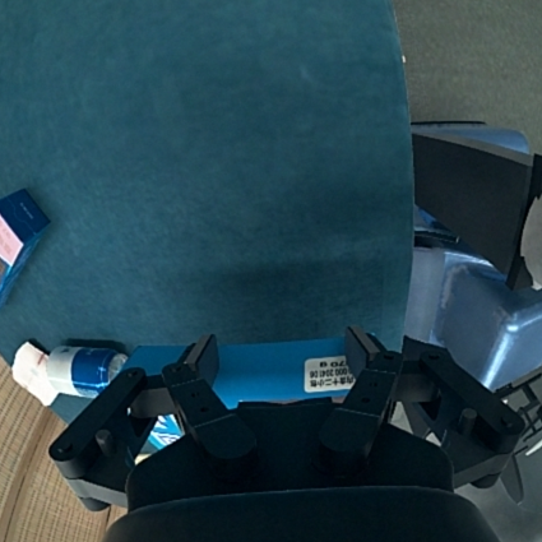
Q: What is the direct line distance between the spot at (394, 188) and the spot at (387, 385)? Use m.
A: Approx. 0.183 m
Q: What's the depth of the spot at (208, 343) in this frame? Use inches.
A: Approx. 5.2 in
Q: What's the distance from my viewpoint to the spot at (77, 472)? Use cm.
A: Approx. 4.9 cm
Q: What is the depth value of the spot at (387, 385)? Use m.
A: Approx. 0.075 m
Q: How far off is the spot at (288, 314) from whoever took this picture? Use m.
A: Approx. 0.277 m
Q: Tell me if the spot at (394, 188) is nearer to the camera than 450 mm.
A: Yes
